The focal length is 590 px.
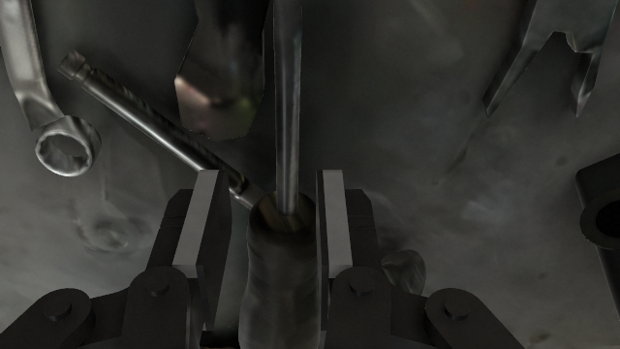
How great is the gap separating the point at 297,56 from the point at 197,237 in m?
0.052

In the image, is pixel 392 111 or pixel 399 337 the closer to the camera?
pixel 399 337

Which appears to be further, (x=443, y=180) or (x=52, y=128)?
(x=443, y=180)

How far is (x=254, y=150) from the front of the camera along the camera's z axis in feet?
0.673

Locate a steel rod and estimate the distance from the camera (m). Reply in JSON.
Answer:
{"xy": [191, 156], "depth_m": 0.190}

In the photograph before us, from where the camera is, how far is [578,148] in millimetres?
204

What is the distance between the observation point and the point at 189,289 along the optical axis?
4.97 inches

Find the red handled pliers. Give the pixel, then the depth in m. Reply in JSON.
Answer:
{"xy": [584, 33], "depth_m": 0.170}

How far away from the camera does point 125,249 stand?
0.235 metres

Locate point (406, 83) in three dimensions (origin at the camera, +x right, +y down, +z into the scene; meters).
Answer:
(0.031, -0.029, 0.189)

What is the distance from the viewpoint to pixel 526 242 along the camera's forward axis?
0.231 meters

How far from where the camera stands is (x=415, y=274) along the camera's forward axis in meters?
0.207

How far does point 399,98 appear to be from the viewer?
192mm

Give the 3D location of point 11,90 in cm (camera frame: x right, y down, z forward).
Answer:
(-9.7, -2.7, 19.1)

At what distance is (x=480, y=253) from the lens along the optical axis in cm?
23.5

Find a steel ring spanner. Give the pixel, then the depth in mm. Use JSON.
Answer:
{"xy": [15, 12], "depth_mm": 168}

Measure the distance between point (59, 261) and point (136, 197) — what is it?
50 millimetres

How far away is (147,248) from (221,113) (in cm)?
7.9

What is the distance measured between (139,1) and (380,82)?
0.253 feet

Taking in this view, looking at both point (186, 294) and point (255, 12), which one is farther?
point (255, 12)
